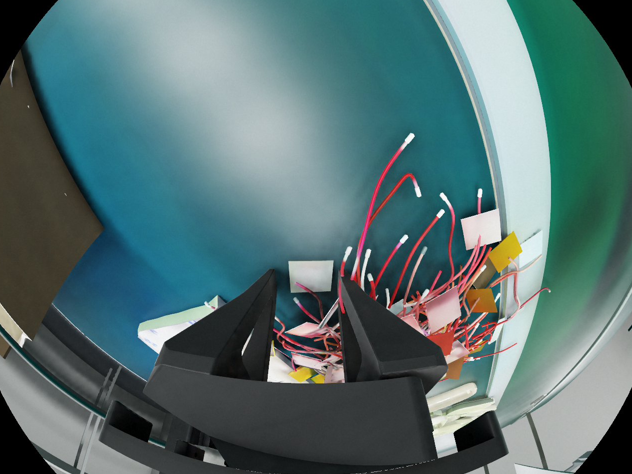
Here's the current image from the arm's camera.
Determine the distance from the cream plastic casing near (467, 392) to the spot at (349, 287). 33.9 cm
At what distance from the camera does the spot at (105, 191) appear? 9.7 cm
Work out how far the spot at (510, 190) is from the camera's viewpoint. 9.0 cm
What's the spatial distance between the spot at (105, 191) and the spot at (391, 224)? 15.5 cm
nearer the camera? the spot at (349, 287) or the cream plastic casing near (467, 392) the spot at (349, 287)
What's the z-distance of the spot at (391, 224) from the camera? 11.1 cm
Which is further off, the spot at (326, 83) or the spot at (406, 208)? the spot at (406, 208)
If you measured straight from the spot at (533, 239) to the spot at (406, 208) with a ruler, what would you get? 9.0 cm
